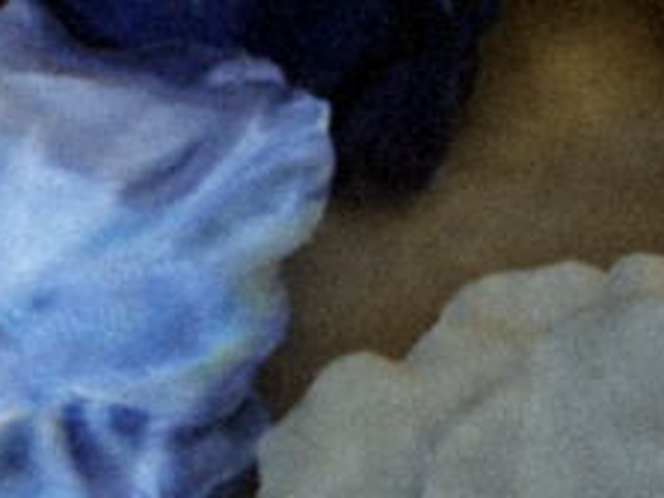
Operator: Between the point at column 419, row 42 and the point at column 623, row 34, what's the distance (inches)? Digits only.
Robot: 4.6
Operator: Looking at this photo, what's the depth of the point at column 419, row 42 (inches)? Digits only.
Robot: 34.9
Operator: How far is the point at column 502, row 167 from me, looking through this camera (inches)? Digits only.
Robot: 36.4
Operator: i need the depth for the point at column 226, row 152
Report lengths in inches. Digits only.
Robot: 33.5
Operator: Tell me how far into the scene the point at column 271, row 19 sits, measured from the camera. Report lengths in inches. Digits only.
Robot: 34.7
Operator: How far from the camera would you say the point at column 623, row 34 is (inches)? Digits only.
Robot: 37.7
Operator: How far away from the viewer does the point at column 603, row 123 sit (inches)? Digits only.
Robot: 36.6
